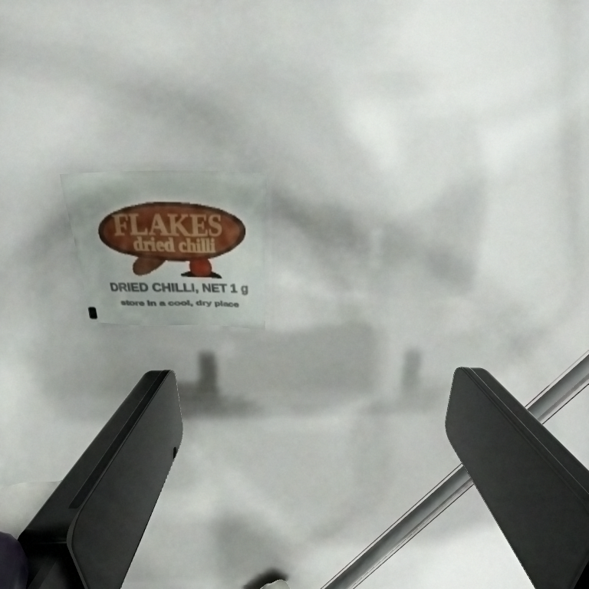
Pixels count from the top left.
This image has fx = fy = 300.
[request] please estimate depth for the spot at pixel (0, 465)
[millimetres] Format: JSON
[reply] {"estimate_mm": 129}
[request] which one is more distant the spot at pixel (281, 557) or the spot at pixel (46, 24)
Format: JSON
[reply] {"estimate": "spot at pixel (281, 557)"}
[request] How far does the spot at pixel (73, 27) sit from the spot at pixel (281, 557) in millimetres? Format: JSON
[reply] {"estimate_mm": 219}
